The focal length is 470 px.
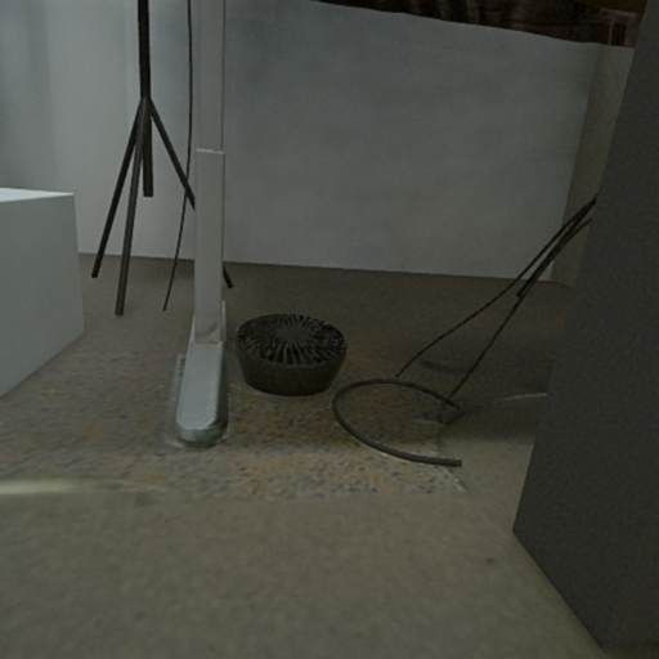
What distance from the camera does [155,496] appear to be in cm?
53.6

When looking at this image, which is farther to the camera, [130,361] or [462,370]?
[462,370]

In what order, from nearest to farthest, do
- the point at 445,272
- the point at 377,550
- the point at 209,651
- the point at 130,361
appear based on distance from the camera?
the point at 209,651 < the point at 377,550 < the point at 130,361 < the point at 445,272

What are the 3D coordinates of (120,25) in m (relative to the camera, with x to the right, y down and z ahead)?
(-0.722, -1.051, 1.627)

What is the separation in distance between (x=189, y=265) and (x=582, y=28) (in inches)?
55.61

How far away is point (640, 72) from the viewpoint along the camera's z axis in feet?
1.239

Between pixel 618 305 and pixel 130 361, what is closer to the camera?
pixel 618 305

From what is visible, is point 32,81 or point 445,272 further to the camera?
point 445,272

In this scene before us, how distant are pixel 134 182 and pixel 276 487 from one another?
895 mm

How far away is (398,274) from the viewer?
1.972 metres

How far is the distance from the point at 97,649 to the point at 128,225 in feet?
3.160

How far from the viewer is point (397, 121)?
1.866 metres

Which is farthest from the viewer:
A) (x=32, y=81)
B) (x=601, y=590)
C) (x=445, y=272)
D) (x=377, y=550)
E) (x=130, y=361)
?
(x=445, y=272)

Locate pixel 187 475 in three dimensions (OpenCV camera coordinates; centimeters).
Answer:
(-17.4, 17.9, 57.7)

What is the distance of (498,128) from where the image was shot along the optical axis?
6.359 ft

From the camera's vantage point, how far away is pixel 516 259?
2.118m

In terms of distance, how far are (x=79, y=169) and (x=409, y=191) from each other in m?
1.273

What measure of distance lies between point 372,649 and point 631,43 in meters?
1.576

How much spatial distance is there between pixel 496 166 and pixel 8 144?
6.127 ft

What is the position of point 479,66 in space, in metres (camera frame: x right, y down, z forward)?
(0.591, -1.038, 1.857)

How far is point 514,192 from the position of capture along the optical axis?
79.81 inches

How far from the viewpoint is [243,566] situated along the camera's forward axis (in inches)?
17.80

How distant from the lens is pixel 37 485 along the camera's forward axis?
53.5 cm
